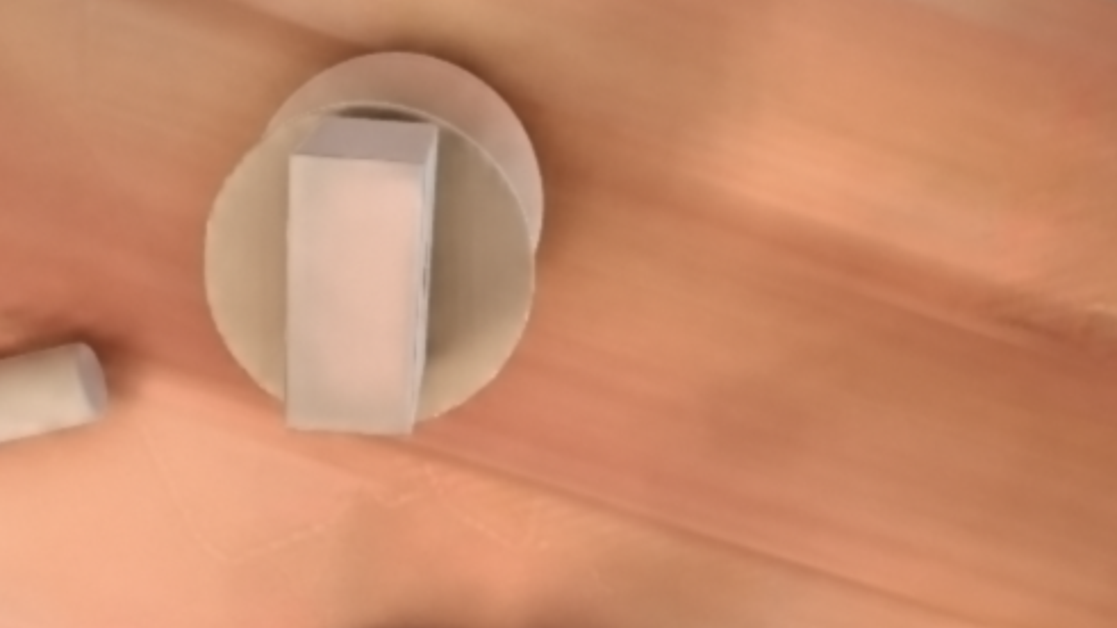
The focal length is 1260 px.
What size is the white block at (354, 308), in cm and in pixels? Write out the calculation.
Physical size: about 3.6 cm
Endpoints: (347, 432), (365, 118)
Size in pixels = sqrt((365 - 347)^2 + (432 - 118)^2) = 315 px
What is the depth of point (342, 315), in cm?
12.8
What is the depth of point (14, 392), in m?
0.202
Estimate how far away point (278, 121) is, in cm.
18.3
